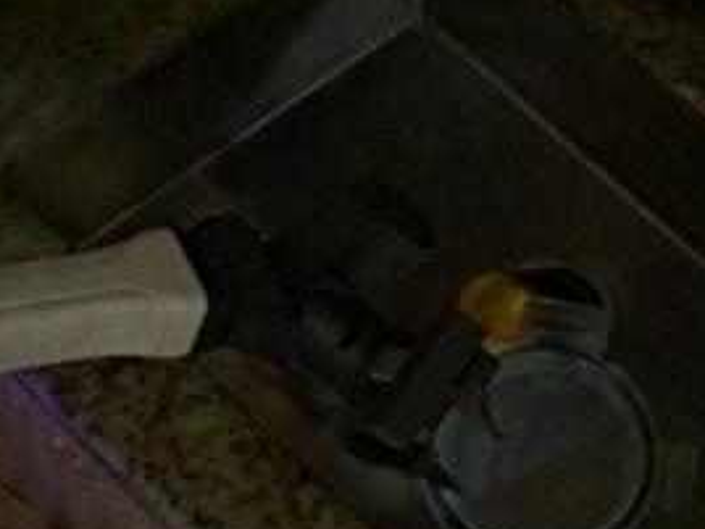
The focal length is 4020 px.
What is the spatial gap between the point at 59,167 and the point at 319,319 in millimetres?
326

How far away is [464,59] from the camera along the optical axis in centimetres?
293.2

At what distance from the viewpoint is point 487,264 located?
2828mm

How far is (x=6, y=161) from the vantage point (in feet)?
8.884

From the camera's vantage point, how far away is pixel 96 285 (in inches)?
94.50

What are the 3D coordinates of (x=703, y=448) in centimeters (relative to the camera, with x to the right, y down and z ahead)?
(24.0, 12.6, 273.6)

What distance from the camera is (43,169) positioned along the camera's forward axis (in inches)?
108.10

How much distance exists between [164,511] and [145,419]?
0.068 m

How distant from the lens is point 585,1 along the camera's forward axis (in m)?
2.771

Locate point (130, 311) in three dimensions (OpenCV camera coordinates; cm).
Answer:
(-13.2, 2.8, 240.5)

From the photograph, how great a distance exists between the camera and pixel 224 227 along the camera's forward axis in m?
2.466

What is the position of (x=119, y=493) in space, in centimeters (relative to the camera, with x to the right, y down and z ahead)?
(-15.4, 15.1, 266.4)

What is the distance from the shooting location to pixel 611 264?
2.826 metres

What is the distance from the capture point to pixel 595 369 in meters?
2.735
